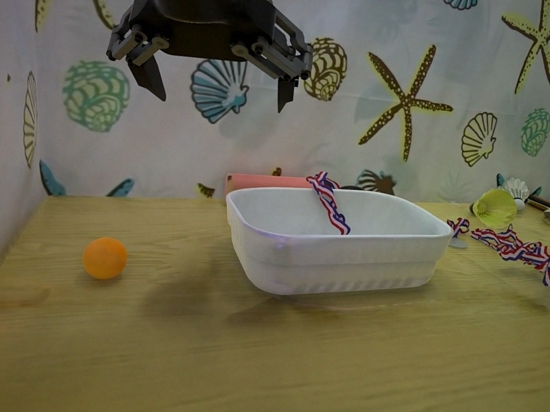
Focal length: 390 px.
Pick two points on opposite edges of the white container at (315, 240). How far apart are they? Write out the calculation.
True size ≈ 23.1 cm
Edges: (232, 240), (449, 240)
Size in pixels = 449 − 232 = 217 px
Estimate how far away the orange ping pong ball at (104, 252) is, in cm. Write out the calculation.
True size ≈ 4.0 cm
Edges: (104, 237), (104, 278)
Size in pixels = 278 − 237 = 41 px
Distance from the camera = focal length × true size / size in pixels = 390 × 4.0 / 41 = 38.0 cm
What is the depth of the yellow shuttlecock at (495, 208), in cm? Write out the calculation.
True size ≈ 6.7 cm
Edges: (482, 222), (509, 194)
Size in pixels = √((509 − 482)² + (222 − 194)²) = 39 px
Distance from the camera = focal length × true size / size in pixels = 390 × 6.7 / 39 = 67.0 cm
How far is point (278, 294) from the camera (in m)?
0.39
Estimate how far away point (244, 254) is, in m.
0.41
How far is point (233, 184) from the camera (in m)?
0.62
